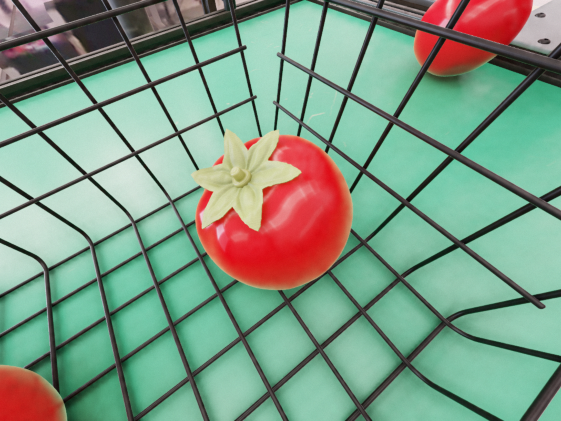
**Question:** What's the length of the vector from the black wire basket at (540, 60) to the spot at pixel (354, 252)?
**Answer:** about 9.5 cm

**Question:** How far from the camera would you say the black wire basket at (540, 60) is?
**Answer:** about 5.5 cm

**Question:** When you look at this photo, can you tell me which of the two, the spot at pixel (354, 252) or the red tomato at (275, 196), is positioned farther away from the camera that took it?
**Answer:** the spot at pixel (354, 252)

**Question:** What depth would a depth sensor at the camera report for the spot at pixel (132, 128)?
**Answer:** about 18.6 cm

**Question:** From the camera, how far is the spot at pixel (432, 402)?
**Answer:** about 9.3 cm

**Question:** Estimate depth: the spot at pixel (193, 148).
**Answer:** about 17.1 cm

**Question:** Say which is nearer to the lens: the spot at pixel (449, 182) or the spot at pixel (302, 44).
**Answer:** the spot at pixel (449, 182)

